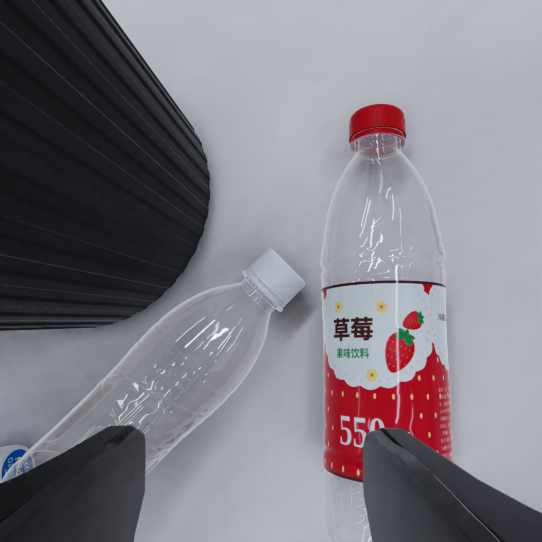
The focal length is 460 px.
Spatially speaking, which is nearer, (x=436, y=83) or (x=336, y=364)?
(x=336, y=364)

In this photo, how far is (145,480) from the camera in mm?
296

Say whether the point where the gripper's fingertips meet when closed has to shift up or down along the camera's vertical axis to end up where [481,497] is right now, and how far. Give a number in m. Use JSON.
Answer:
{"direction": "up", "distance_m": 0.017}

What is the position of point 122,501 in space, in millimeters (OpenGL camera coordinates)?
(-22, -34, -68)

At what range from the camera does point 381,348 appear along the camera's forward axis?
20.9 centimetres

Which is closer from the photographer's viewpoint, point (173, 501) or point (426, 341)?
point (426, 341)

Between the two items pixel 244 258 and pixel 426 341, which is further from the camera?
pixel 244 258

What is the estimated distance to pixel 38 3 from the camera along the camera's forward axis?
5.94 inches

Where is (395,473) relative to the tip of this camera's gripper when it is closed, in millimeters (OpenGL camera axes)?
(20, 15, 19)

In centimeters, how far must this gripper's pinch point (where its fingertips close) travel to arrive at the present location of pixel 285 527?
21.7

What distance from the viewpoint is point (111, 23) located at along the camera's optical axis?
20.9 cm

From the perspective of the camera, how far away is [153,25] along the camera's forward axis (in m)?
0.359

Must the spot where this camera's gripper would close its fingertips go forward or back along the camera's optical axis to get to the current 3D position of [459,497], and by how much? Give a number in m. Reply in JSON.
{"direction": "back", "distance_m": 0.030}

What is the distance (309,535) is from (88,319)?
182mm

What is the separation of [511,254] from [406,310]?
0.307ft

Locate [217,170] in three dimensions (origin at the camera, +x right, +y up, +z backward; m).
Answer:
(-0.037, 0.071, -0.321)

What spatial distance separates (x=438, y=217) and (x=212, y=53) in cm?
20.4

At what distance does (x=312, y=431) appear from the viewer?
27.3 cm

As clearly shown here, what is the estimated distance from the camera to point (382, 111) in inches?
9.65

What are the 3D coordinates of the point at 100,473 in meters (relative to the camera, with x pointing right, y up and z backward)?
(-0.023, -0.027, -0.060)

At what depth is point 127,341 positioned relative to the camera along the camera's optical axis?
1.039 ft

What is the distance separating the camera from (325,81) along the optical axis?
12.21 inches

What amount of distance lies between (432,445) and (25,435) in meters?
0.279

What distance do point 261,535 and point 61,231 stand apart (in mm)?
208

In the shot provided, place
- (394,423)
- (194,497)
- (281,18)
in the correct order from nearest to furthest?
1. (394,423)
2. (194,497)
3. (281,18)

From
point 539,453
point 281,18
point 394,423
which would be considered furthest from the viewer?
point 281,18

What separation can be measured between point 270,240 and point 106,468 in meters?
0.245
